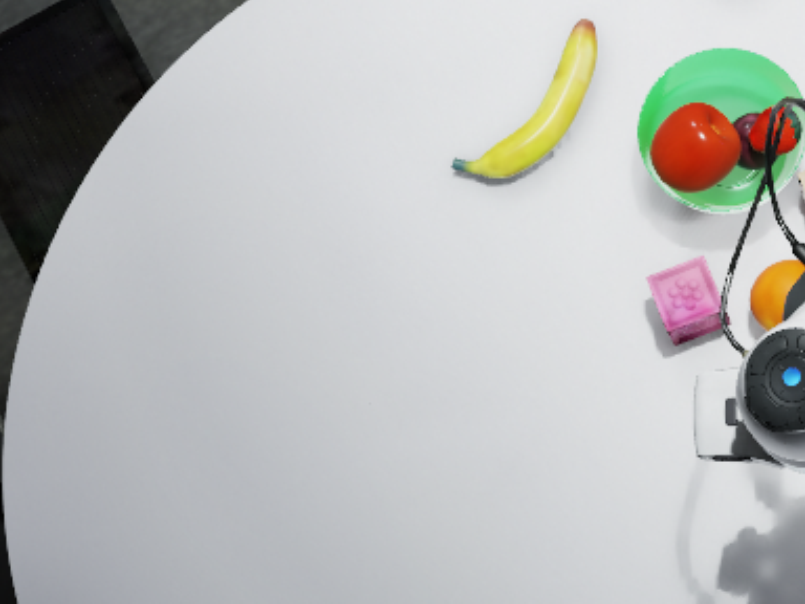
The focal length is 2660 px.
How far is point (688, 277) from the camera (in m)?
2.342
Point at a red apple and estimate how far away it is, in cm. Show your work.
Location: (680, 145)
Opposite edges: (662, 181), (726, 117)
Span in pixels = √((726 − 662)² + (181 − 117)²) = 91 px
Real span ≈ 8.1 cm
Depth = focal length × real span ÷ span in pixels = 2660 × 8.1 ÷ 91 = 236.8 cm
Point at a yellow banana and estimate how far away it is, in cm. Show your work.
Location: (541, 135)
Opposite edges: (484, 176), (597, 49)
Span in pixels = √((597 − 484)² + (176 − 49)²) = 170 px
Real span ≈ 15.6 cm
Depth = focal length × real span ÷ span in pixels = 2660 × 15.6 ÷ 170 = 244.1 cm
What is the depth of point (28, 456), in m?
2.386
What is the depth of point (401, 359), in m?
2.390
